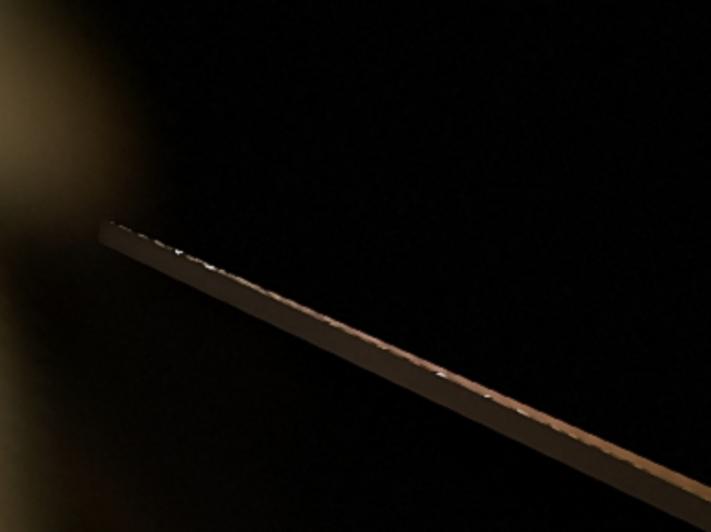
Input: Kindly provide the distance between pixel (x=34, y=361) and pixel (x=259, y=294).
A. 228 millimetres
B. 140 millimetres
C. 371 millimetres
Output: A. 228 millimetres
Input: Estimate the true distance between pixel (x=591, y=368) and pixel (x=331, y=187).
A. 518 millimetres
B. 910 millimetres
C. 168 millimetres
D. 295 millimetres
Output: C. 168 millimetres
Input: What depth does the camera see pixel (x=547, y=396) at?
A. 1064 millimetres
B. 551 millimetres
C. 2056 millimetres
D. 285 millimetres
Output: A. 1064 millimetres
Input: Could you figure out which of pixel (x=708, y=84) and pixel (x=130, y=327) is farther away?
A. pixel (x=708, y=84)
B. pixel (x=130, y=327)
Output: B. pixel (x=130, y=327)
Input: Depth to pixel (x=259, y=294), please.
A. 1172 millimetres
B. 2526 millimetres
C. 1720 millimetres
Output: A. 1172 millimetres
